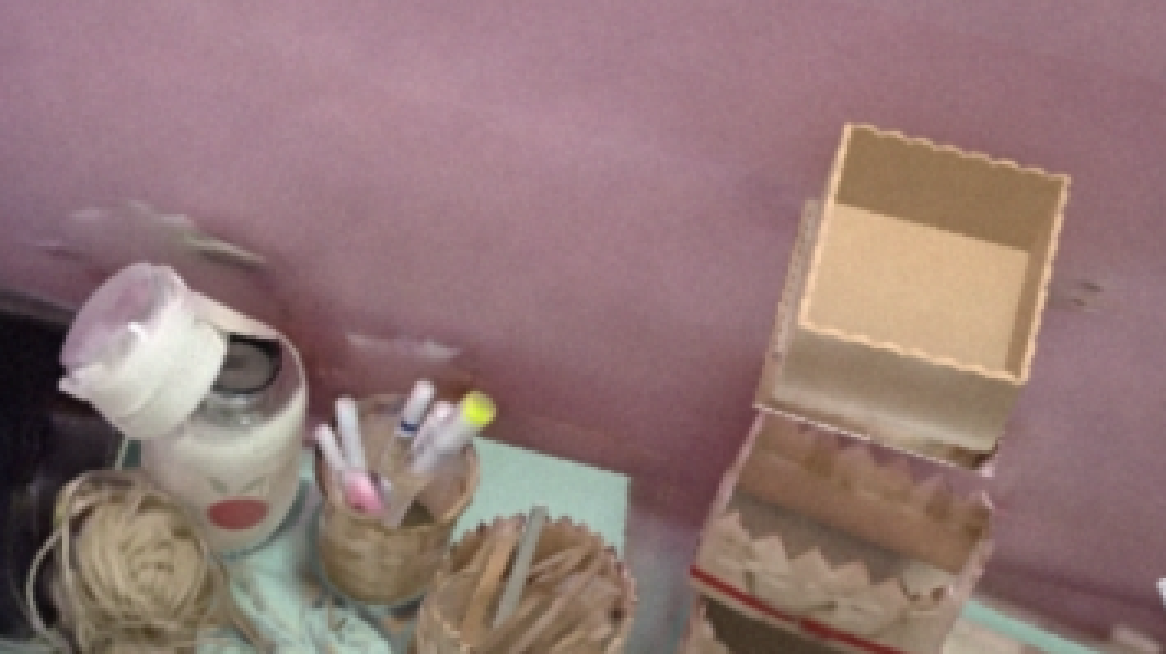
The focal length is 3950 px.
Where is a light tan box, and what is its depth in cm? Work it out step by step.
Location: (888, 346)
Endpoints: (876, 443), (952, 147)
Apparent span = sqrt((952 - 876)^2 + (443 - 147)^2) = 306 px
True span ≈ 12.8 cm
Distance from the camera = focal length * true span / apparent span = 3950 * 12.8 / 306 = 165.2 cm
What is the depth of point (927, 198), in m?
1.681
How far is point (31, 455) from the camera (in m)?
1.978
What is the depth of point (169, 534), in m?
1.937
